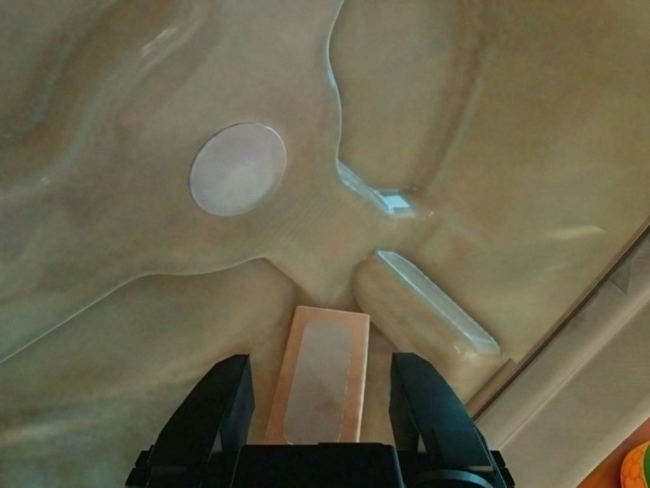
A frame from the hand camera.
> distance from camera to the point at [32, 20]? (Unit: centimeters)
7.5 centimeters
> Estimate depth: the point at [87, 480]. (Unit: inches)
5.1 inches
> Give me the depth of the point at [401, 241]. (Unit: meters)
0.188 meters
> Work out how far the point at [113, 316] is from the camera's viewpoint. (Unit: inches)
5.1 inches
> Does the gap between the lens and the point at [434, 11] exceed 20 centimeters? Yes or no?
No
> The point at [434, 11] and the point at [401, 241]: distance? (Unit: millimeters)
95 millimeters
